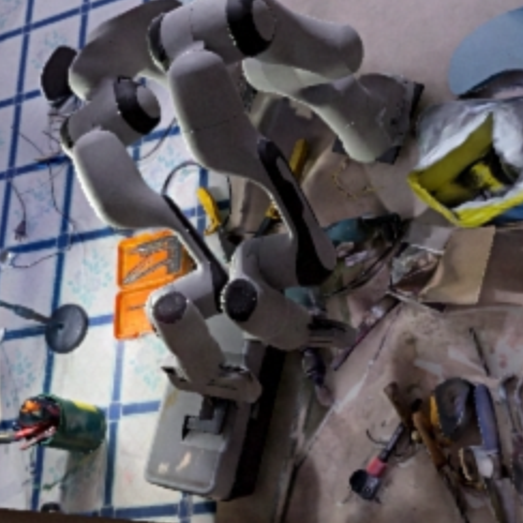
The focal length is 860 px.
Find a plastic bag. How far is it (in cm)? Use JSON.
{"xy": [483, 163], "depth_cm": 181.3}
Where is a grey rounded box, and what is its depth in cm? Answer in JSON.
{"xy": [189, 440], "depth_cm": 178.6}
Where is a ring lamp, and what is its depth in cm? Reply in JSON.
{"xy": [65, 335], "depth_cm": 220.0}
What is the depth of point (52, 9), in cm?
262.5
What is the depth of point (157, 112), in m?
1.686
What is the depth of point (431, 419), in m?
1.720
